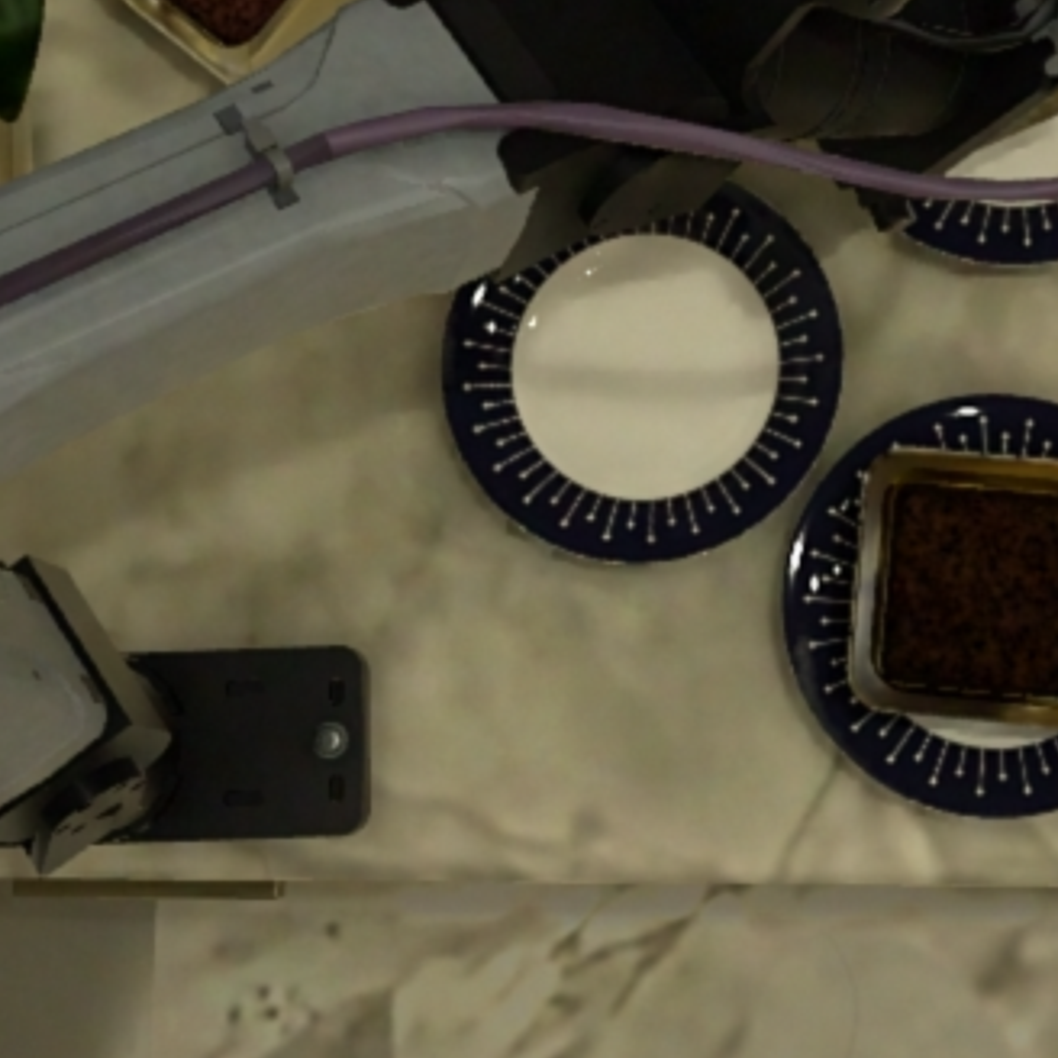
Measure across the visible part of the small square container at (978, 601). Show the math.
Actual size ≈ 9.2 cm
Opposite edges: (978, 722), (1001, 455)
Size in pixels = √((1001 − 978)² + (722 − 455)²) = 268 px
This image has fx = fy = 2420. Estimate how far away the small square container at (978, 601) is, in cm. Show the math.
Depth = focal length × actual size / size in pixels = 2420 × 9.2 / 268 = 83.1 cm
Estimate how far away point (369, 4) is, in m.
0.566
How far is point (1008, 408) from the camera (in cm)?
87.5
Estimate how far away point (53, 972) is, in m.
1.492
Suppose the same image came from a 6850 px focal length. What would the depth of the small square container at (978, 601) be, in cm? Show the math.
Depth = focal length × actual size / size in pixels = 6850 × 9.2 / 268 = 235.1 cm
